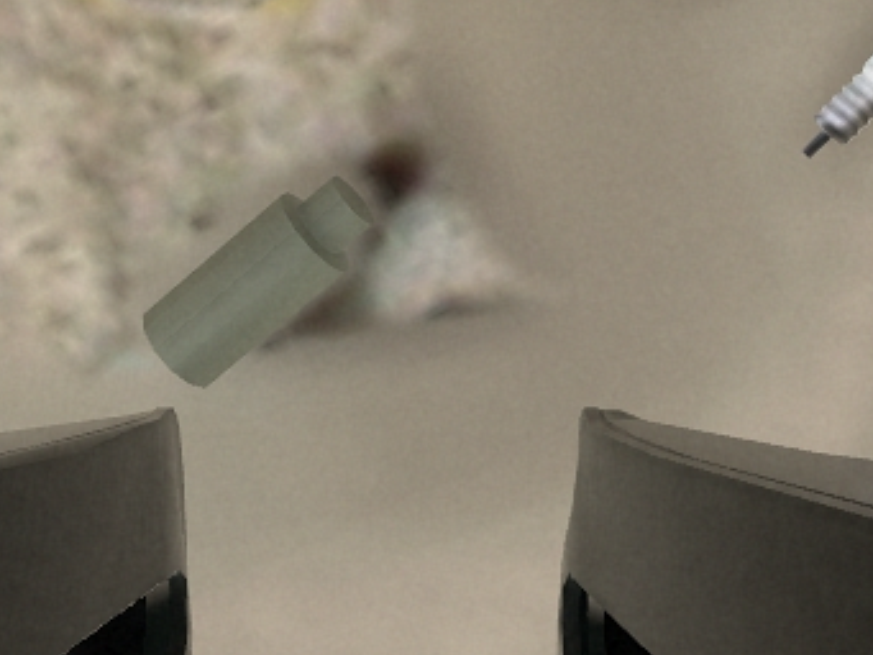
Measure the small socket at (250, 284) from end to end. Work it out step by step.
Actual size ≈ 6.5 cm
Edge pixels: (161, 359), (358, 196)
Size in pixels = √((358 − 161)² + (359 − 196)²) = 256 px
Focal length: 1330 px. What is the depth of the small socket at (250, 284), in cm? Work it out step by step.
Distance from the camera = focal length × actual size / size in pixels = 1330 × 6.5 / 256 = 33.8 cm
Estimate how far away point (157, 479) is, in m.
0.074
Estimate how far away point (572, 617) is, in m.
0.078
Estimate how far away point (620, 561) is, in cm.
6.3
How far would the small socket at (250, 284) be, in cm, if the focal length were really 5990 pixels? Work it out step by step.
Distance from the camera = focal length × actual size / size in pixels = 5990 × 6.5 / 256 = 152.1 cm
